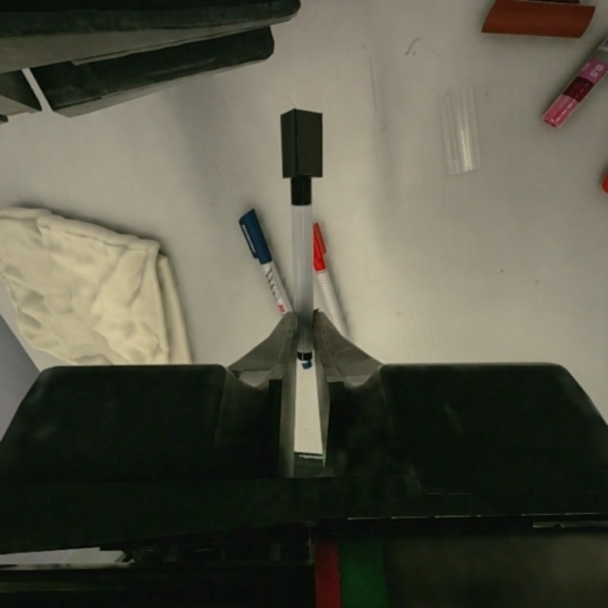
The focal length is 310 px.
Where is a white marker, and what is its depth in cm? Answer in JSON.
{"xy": [303, 293], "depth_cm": 13.9}
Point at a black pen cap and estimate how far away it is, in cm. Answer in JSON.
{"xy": [310, 145], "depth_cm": 12.0}
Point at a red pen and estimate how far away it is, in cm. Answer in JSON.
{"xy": [569, 104], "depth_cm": 14.8}
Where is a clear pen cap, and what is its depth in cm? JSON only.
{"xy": [460, 122], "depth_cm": 16.4}
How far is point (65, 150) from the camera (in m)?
0.29
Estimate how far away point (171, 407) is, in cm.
3.1
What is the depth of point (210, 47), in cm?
10.7
